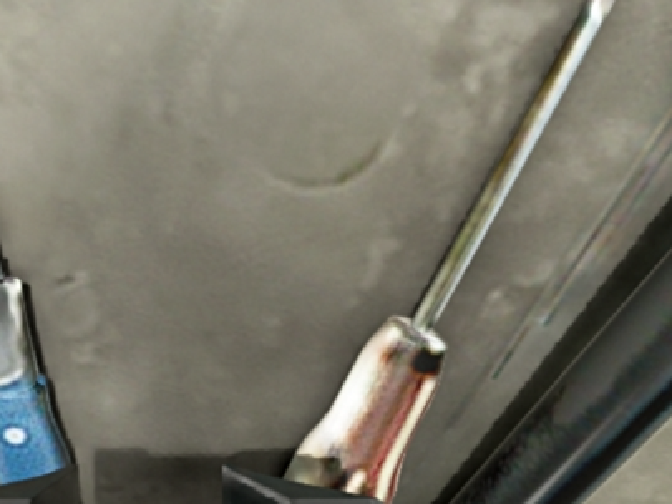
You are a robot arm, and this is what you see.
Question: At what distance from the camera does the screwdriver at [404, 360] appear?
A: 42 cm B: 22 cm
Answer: B

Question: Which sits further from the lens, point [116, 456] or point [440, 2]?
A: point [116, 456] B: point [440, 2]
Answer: A

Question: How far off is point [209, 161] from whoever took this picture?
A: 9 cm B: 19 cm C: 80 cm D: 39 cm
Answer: B

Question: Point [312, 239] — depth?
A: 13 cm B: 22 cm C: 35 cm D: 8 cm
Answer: B

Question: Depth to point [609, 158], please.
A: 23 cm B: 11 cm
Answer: A

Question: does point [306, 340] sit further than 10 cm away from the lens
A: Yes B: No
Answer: A

